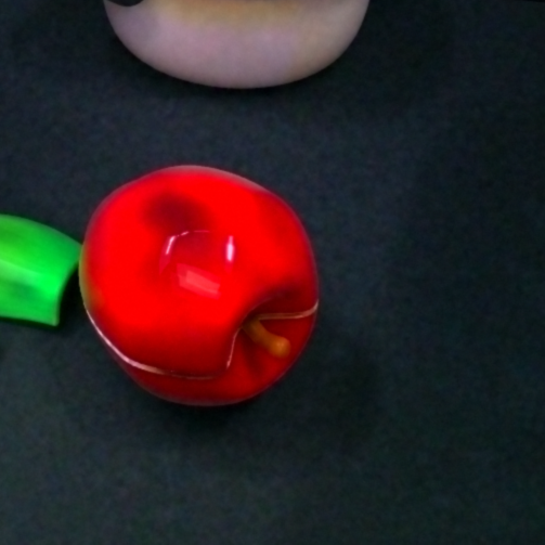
Not the length, the width: how wide is the red toy fruit at (224, 257)? -> Roughly 0.049 m
Tell me the distance between the camera and the red toy fruit at (224, 257). -> Roughly 0.141 m
